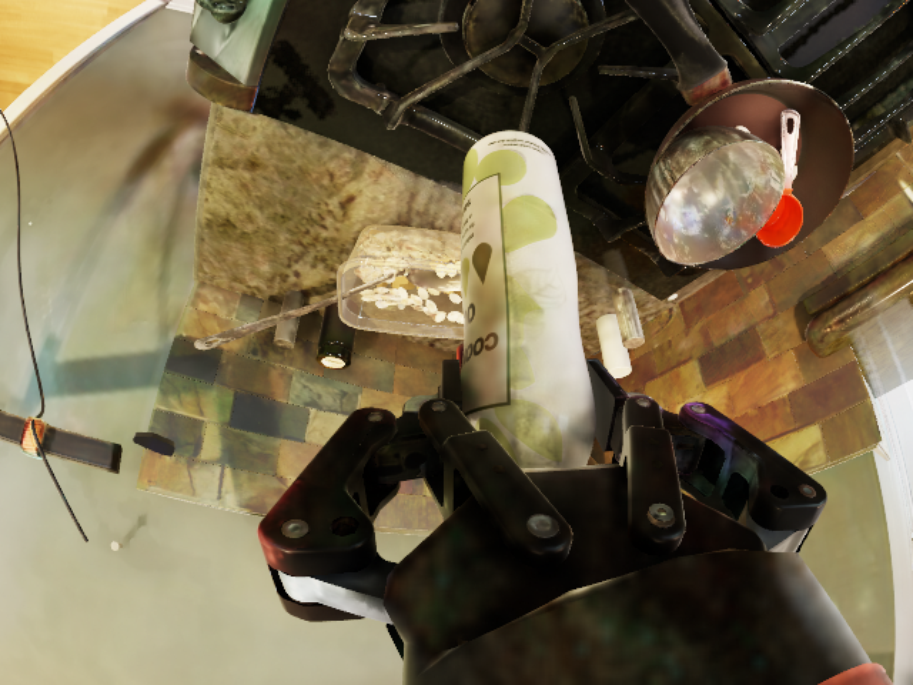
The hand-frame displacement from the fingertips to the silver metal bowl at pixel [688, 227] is 0.173 m to the right, 0.059 m up and 0.162 m forward.
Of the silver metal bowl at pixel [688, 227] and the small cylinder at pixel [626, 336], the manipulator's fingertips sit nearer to the silver metal bowl.
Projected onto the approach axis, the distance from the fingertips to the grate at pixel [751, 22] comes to 0.087 m.
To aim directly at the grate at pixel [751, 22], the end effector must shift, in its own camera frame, up.
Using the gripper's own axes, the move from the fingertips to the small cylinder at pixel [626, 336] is 0.198 m to the right, 0.091 m down and 0.315 m forward.
